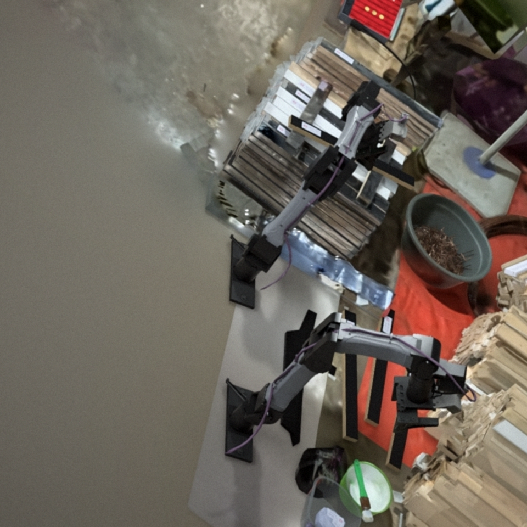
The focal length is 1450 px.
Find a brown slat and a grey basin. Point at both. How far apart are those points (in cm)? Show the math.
Brown slat: at (335, 73), depth ≈ 425.7 cm
Grey basin: at (448, 214), depth ≈ 449.7 cm
Difference in the image plane ≈ 53.9 cm
Depth difference = 449.7 − 425.7 = 24.0 cm
Distance = √(difference in the image plane² + depth difference²) = √(53.9² + 24.0²) = 59.0 cm
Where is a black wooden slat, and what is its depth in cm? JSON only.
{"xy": [347, 414], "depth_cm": 386.4}
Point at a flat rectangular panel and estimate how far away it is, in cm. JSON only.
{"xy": [479, 178], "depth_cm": 476.1}
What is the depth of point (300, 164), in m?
4.027
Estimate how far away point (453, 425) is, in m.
3.910
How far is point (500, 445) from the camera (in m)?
3.742
